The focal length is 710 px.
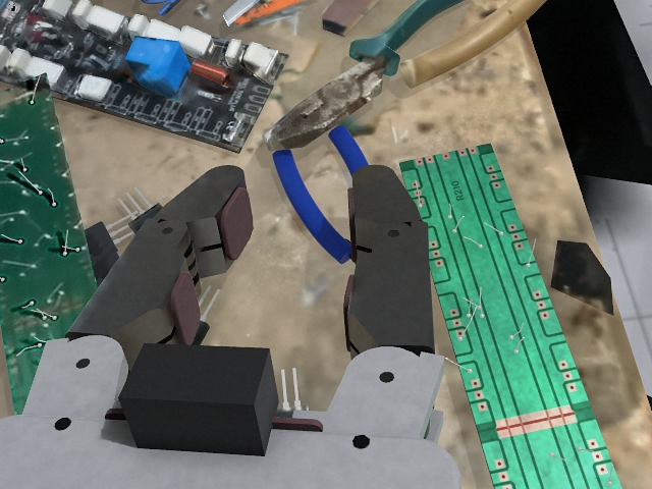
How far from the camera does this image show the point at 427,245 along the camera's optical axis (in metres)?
0.291

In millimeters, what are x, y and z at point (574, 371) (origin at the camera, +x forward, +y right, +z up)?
(317, 111, -57)

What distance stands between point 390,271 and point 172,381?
105mm

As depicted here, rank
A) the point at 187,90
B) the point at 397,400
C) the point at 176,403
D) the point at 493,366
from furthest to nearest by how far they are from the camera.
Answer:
the point at 187,90
the point at 493,366
the point at 397,400
the point at 176,403

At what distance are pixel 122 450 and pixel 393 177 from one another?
7.09 inches

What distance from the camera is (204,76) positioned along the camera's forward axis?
1.404ft

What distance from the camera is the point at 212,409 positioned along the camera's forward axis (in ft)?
0.656

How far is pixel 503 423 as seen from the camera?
0.309 metres

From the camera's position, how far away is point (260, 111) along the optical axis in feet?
1.367

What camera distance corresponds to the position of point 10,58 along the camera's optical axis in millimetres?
451

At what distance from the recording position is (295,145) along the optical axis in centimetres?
38.9

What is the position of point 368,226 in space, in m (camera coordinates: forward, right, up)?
(0.312, 0.019, 0.008)

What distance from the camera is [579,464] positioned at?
0.977ft

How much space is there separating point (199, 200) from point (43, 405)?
12.8 cm

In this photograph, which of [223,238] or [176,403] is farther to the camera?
[223,238]

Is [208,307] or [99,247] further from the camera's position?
[99,247]

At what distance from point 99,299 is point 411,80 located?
221 mm

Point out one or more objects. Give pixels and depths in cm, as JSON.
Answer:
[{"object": "long green circuit board", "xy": [496, 308], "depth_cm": 33.5}, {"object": "blue handled side cutters", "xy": [313, 212], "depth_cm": 37.4}]
